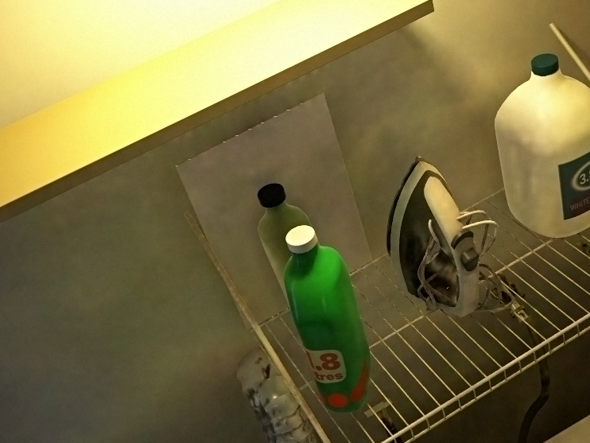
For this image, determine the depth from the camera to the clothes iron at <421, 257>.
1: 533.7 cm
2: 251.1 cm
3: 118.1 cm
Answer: 3
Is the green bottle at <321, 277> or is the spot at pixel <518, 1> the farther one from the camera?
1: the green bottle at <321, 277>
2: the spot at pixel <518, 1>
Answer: 2
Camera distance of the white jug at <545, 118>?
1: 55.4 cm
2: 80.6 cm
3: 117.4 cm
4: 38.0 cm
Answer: 3
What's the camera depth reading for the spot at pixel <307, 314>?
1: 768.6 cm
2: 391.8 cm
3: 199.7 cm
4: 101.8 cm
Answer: 4
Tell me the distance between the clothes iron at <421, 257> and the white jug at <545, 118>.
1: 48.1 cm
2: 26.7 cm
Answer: 2
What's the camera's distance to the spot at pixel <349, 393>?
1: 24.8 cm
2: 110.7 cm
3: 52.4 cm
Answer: 2
